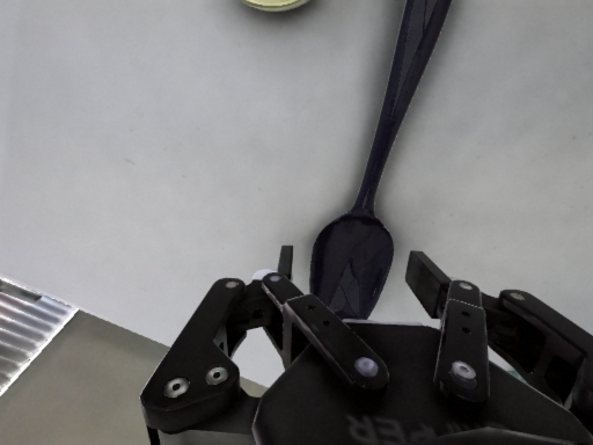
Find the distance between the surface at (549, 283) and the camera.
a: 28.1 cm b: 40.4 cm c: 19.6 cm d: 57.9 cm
c
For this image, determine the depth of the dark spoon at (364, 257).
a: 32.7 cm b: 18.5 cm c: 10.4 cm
b
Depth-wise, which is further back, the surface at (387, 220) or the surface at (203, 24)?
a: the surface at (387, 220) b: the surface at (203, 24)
a
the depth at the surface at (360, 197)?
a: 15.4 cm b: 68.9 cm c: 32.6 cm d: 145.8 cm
a
